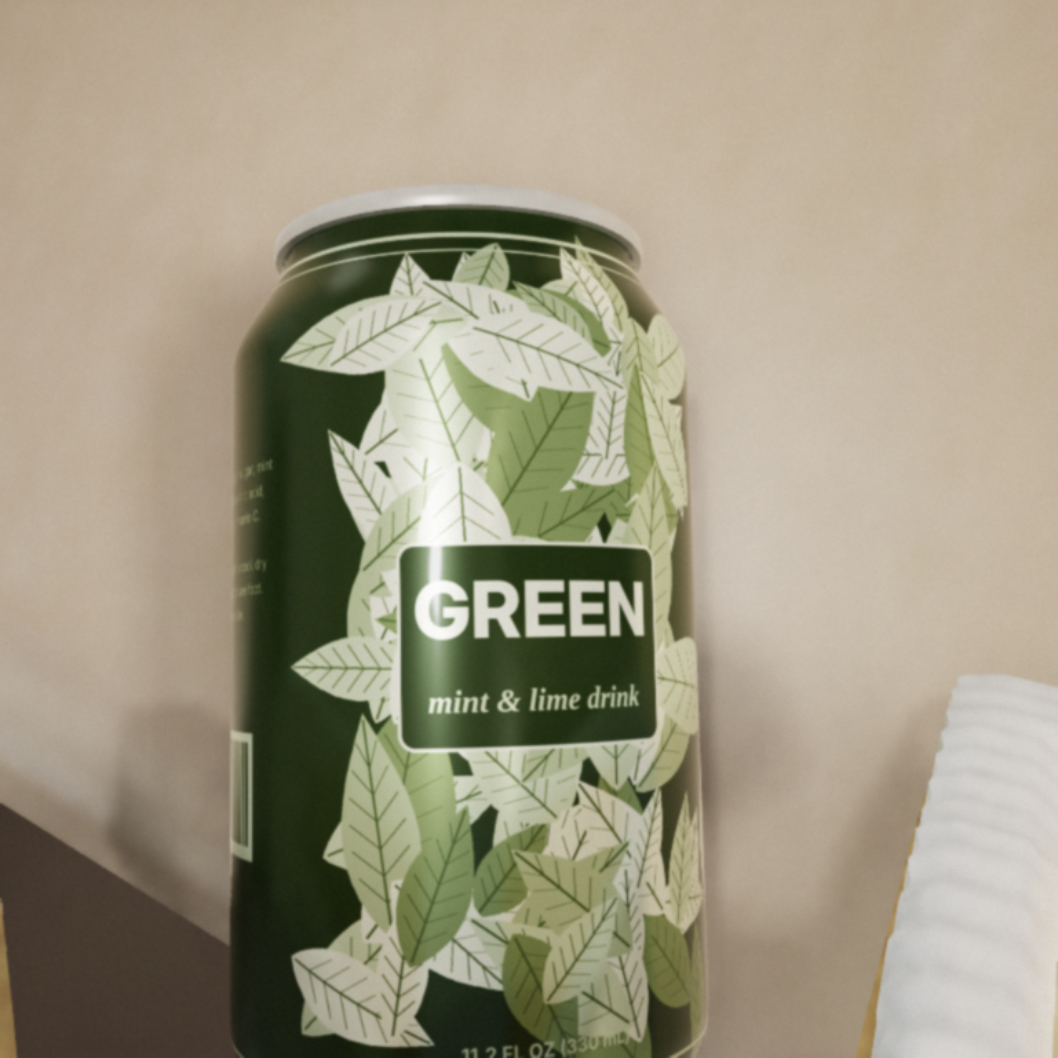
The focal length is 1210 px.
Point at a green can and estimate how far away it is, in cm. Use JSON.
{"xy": [429, 469], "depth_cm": 14.5}
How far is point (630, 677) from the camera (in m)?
0.151
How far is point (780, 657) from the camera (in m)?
0.202
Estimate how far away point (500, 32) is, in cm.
22.0
